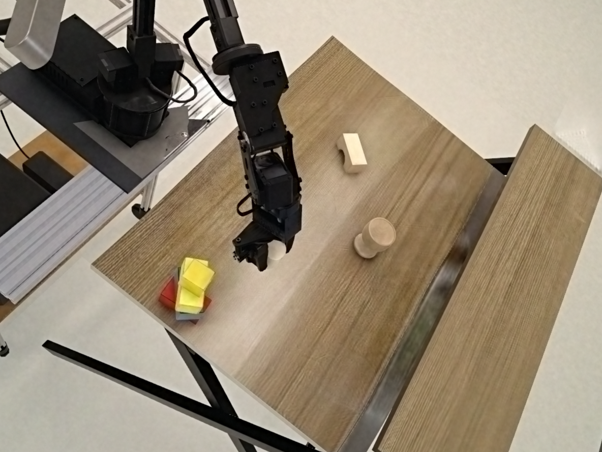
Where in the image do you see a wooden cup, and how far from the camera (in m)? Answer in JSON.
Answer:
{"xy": [374, 235], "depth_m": 0.849}

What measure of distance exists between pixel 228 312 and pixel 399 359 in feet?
0.867

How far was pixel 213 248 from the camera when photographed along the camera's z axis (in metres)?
0.776

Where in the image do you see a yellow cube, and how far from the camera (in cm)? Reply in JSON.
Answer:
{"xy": [192, 277], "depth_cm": 62.3}

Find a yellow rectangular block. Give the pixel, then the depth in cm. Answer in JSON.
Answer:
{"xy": [190, 300], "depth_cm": 64.0}

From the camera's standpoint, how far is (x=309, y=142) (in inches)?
36.18

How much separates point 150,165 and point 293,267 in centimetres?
25.6

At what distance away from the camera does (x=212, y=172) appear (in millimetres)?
829

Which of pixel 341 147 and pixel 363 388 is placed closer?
pixel 363 388

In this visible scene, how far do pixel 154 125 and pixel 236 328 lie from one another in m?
0.315

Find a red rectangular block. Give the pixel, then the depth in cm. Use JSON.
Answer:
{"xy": [170, 292], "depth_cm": 69.5}

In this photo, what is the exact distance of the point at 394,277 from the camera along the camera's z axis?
863mm

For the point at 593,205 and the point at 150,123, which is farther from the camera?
the point at 593,205

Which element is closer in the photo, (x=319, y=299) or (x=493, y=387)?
(x=493, y=387)

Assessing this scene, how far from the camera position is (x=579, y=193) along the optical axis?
0.905 meters

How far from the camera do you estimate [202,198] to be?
0.803m

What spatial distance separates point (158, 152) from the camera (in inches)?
31.40

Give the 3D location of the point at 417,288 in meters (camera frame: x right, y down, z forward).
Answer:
(0.188, 0.100, 0.869)

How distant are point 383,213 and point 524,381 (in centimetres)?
34.1

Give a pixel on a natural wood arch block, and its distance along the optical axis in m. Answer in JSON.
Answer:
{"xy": [358, 158], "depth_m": 0.903}

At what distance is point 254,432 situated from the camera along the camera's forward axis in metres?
0.794

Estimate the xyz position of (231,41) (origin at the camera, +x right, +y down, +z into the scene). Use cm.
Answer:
(-6.3, -16.7, 49.1)
